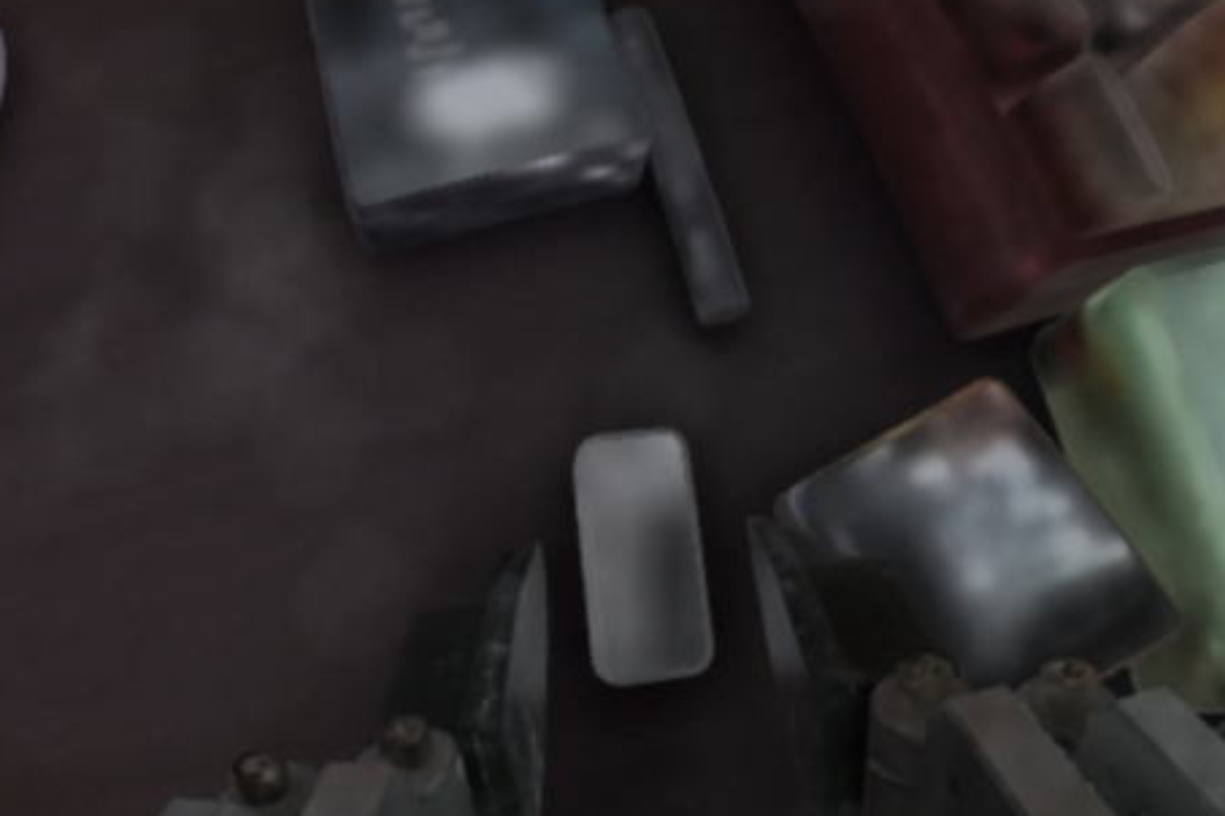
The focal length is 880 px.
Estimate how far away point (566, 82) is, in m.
0.15
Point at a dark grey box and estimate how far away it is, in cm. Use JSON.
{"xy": [496, 128], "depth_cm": 15.2}
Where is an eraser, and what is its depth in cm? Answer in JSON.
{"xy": [642, 501], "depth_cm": 14.4}
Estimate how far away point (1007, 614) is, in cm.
12.5
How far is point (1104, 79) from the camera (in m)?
0.12
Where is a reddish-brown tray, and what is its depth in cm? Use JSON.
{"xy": [937, 147], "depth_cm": 15.1}
